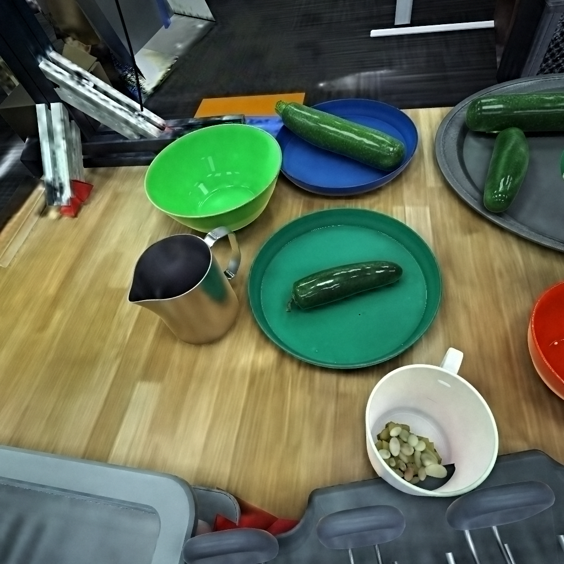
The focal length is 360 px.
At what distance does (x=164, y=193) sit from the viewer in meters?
0.43

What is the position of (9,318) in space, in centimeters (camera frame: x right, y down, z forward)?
(-31.2, 4.1, 41.0)

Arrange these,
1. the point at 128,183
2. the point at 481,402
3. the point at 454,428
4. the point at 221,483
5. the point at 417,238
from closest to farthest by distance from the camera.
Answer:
the point at 481,402 < the point at 454,428 < the point at 221,483 < the point at 417,238 < the point at 128,183

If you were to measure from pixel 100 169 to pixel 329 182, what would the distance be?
354 millimetres

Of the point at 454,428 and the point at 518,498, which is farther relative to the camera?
the point at 454,428

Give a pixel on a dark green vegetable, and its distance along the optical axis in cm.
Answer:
(356, 277), 33.6 cm

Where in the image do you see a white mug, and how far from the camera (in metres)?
(460, 406), 0.236 metres

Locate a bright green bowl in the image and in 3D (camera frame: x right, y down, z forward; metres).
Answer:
[185, 176], at (-0.123, -0.134, 0.456)

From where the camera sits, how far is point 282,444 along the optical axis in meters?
0.29

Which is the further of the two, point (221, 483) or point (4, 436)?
point (4, 436)

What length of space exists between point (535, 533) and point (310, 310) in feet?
0.74

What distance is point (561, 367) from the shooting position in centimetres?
29.1

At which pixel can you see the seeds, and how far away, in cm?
(428,455), 25.1 cm

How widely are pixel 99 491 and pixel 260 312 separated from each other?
0.20 meters

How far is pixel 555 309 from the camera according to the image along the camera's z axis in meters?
0.29

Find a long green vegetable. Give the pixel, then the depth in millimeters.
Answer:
(356, 137), 432 millimeters

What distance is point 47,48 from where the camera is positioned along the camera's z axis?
440mm

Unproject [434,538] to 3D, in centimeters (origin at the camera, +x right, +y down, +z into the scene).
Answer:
(9.6, 16.2, 22.5)

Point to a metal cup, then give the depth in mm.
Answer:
(188, 297), 290 mm

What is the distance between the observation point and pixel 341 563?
0.23 metres

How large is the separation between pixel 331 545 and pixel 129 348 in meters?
0.27

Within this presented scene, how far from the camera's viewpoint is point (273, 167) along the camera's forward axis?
1.384ft

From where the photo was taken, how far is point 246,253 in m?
0.41
